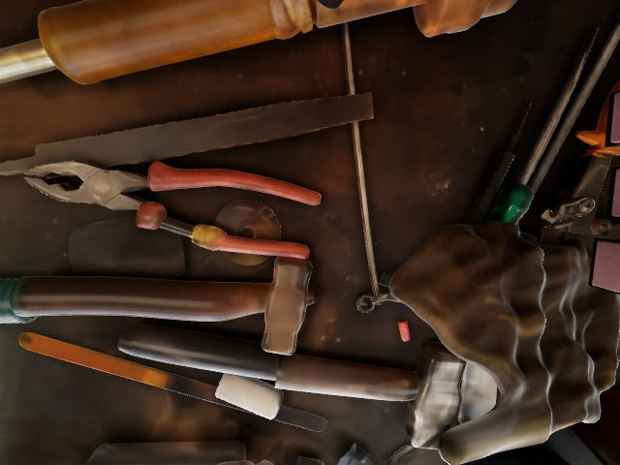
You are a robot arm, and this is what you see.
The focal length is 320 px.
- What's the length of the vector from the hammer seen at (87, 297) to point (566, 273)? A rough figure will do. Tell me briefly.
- Straight line: 34 cm.
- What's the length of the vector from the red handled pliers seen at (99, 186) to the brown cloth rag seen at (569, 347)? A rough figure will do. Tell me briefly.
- Straight line: 35 cm.
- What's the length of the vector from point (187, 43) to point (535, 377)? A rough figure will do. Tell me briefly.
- Straight line: 30 cm.
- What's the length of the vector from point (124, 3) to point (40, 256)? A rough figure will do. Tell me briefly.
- Straight line: 20 cm.
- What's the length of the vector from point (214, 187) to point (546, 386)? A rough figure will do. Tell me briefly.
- Straight line: 27 cm.
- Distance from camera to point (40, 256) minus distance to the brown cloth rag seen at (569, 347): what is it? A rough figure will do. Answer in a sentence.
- It's 4 cm deeper.
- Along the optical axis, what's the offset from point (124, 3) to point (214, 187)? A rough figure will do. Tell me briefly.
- 6 cm.
